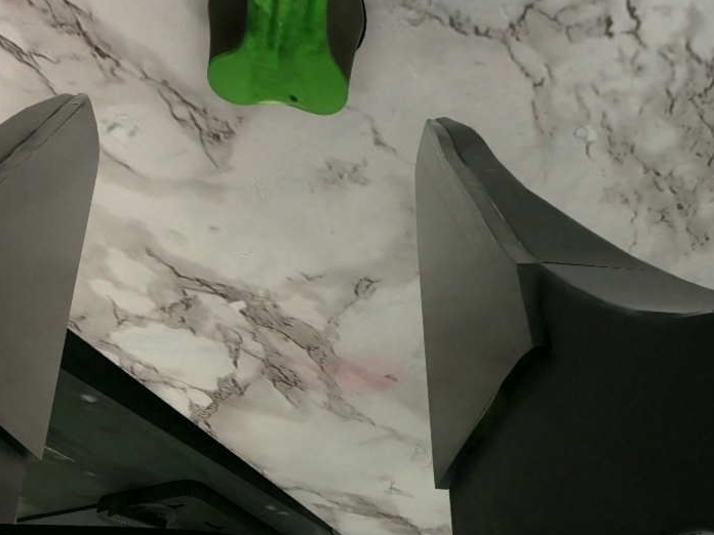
<question>Looking at this photo, what's the depth of point <394, 72>? (in meters)</question>
<answer>0.220 metres or so.</answer>
<question>Looking at this photo, what's the depth of point <395, 375>? (in meters)</question>
<answer>0.353 metres or so.</answer>
<question>Looking at this photo, what's the depth of point <261, 291>? (in meters)</question>
<answer>0.304 metres or so.</answer>
<question>Looking at this photo, what's the depth of point <708, 291>? (in meters)</question>
<answer>0.079 metres or so.</answer>
<question>Looking at this photo, what's the depth of point <315, 303>? (in meters)</question>
<answer>0.310 metres or so.</answer>
